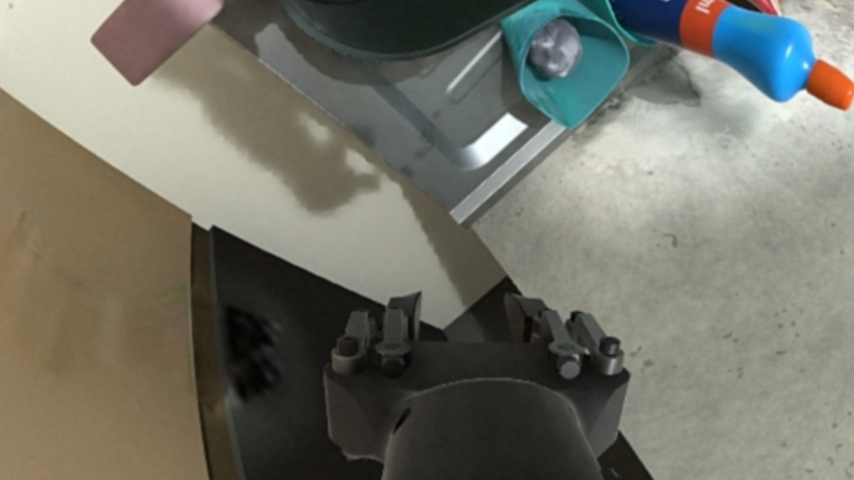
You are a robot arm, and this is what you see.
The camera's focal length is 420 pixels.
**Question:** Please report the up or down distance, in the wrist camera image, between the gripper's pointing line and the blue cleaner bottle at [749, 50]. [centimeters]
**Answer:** Up: 16.7 cm

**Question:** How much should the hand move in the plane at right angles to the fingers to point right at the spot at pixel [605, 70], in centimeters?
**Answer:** Right: 14.1 cm, then up: 17.1 cm

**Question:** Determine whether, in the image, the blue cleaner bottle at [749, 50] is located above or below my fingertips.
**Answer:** Above

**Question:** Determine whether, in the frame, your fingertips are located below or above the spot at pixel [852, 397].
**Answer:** Above

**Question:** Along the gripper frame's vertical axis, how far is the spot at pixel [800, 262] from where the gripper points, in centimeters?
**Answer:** Up: 0.9 cm

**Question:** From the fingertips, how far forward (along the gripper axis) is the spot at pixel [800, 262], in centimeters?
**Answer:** About 4.2 cm

